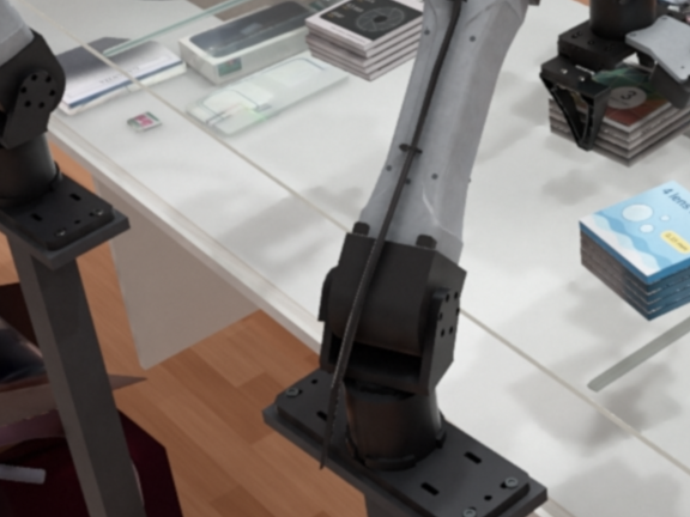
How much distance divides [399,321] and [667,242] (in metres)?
0.288

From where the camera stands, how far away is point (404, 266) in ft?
3.427

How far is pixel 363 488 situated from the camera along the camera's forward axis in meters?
1.107

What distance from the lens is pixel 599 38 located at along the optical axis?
1.377 m

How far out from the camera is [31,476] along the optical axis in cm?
216.8

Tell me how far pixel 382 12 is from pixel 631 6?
12.74 inches

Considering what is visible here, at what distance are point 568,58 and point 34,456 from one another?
1.176 meters

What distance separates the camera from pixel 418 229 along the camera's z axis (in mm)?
1051

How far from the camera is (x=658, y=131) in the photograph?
1.404 metres

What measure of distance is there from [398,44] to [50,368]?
460mm

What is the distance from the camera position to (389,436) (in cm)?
108.0

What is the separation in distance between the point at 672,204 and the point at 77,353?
1.962ft

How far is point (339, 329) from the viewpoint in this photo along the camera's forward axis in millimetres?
1071

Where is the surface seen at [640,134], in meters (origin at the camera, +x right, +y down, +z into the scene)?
(0.256, -0.107, 1.388)

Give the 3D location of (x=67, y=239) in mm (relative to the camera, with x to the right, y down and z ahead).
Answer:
(-235, -16, 1382)

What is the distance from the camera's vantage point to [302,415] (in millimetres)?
1152

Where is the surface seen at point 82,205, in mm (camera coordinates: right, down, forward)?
(-229, -47, 1415)
